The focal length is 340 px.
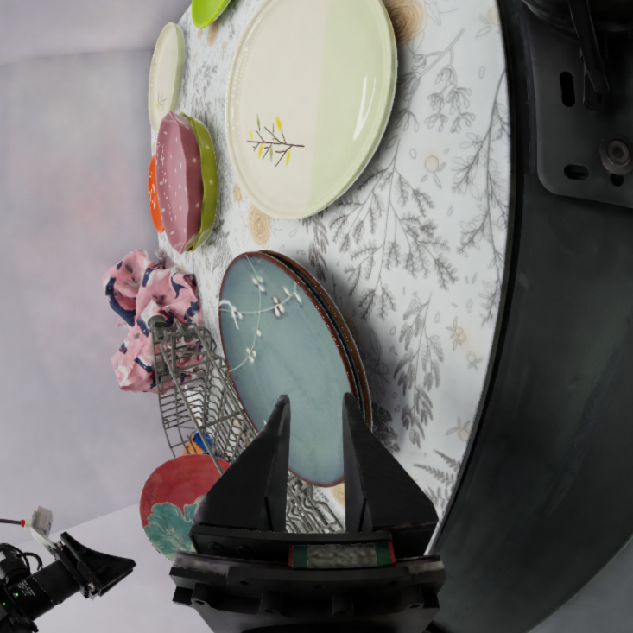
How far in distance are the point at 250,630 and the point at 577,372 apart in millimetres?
170

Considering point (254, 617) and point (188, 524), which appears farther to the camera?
point (188, 524)

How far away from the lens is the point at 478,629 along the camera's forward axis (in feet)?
0.640

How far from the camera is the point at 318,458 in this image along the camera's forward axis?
0.280 metres

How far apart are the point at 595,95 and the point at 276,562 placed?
180 mm

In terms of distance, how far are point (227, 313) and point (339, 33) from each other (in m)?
0.275

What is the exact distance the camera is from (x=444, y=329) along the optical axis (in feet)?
0.604

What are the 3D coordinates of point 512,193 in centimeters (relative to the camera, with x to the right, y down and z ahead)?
(9.5, -6.0, 13.6)

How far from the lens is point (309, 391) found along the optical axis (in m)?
0.278

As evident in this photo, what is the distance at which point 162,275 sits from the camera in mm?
560

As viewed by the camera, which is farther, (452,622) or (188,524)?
(188,524)

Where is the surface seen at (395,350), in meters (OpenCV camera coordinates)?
(0.053, 0.022, 0.218)

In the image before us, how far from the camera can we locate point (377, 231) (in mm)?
206

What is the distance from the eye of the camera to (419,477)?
8.87 inches

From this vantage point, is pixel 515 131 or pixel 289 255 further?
pixel 289 255

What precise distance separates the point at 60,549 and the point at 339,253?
54.4 cm

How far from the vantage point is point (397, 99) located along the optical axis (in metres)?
0.165
